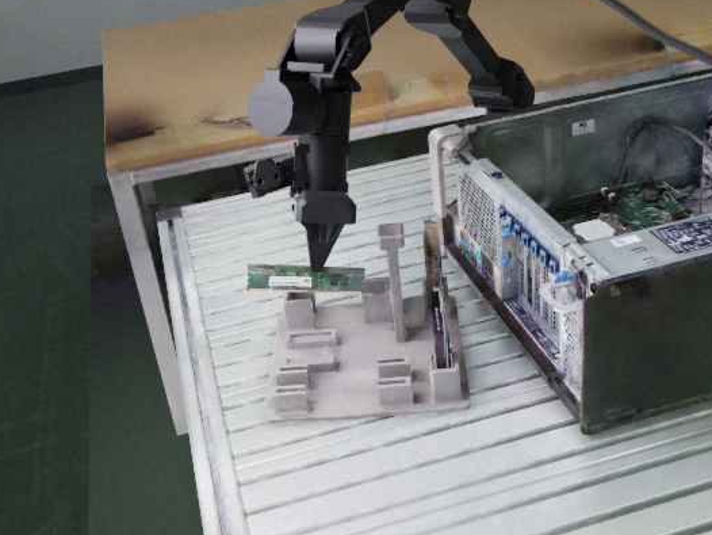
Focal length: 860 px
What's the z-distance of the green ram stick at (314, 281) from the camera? around 98.6cm
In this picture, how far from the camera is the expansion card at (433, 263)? around 99.2cm
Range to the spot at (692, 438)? around 82.7cm
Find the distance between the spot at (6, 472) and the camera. around 215.2cm
